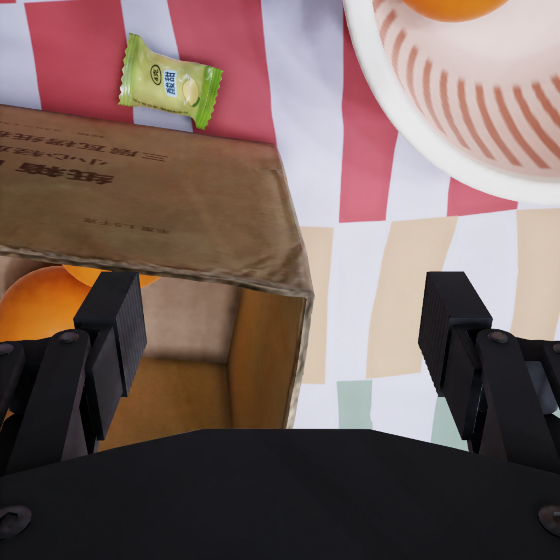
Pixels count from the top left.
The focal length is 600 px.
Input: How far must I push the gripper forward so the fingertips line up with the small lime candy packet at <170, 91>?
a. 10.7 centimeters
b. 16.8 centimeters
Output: b
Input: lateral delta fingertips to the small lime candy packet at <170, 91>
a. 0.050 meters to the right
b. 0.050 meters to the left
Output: b
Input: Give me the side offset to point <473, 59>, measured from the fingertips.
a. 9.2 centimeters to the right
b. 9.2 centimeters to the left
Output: a
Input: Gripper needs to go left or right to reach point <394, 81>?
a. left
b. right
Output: b
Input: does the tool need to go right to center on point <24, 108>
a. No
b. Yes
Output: a
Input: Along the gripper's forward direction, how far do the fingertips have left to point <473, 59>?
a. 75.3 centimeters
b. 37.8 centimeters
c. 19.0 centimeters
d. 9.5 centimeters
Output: c
